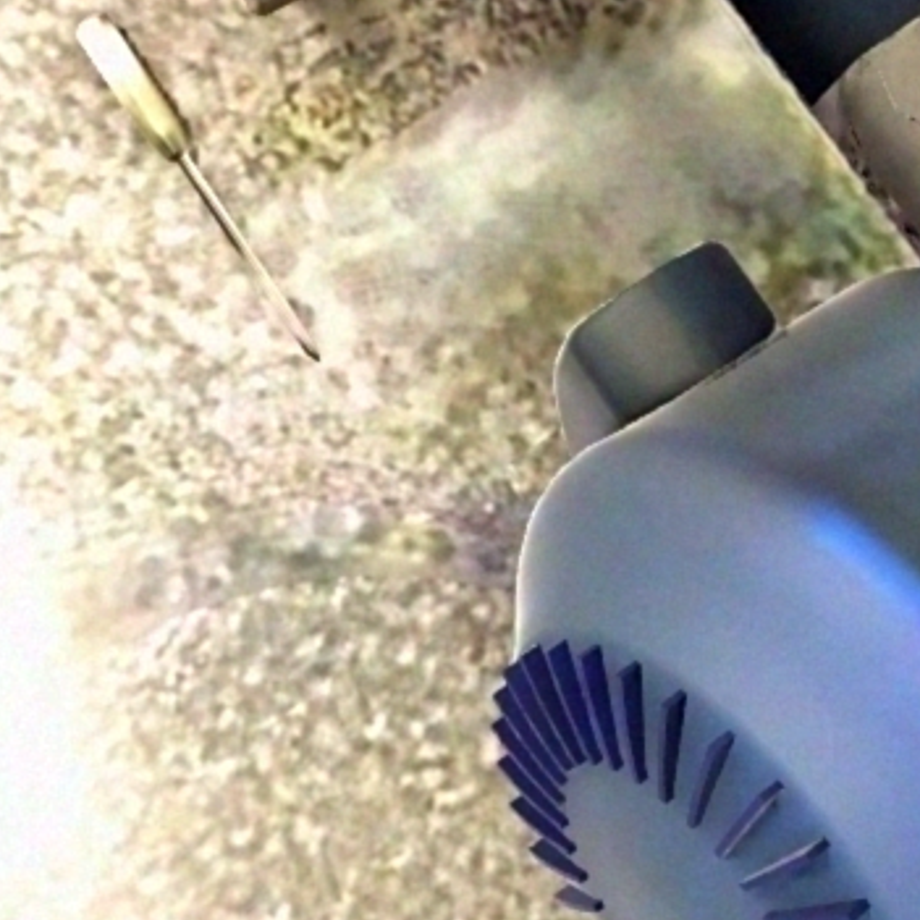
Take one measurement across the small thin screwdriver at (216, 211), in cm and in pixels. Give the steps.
Physical size ≈ 15.0 cm
Endpoints: (87, 18), (316, 361)
Apparent size = √((316 − 87)² + (361 − 18)²) = 412 px
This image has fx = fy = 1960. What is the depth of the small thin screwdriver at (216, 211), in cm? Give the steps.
Depth = focal length × physical size / apparent size = 1960 × 15.0 / 412 = 71.4 cm
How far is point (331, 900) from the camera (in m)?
0.659
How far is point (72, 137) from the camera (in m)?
0.720
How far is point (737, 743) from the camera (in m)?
0.418
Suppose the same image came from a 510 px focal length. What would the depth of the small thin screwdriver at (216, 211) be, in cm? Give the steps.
Depth = focal length × physical size / apparent size = 510 × 15.0 / 412 = 18.6 cm
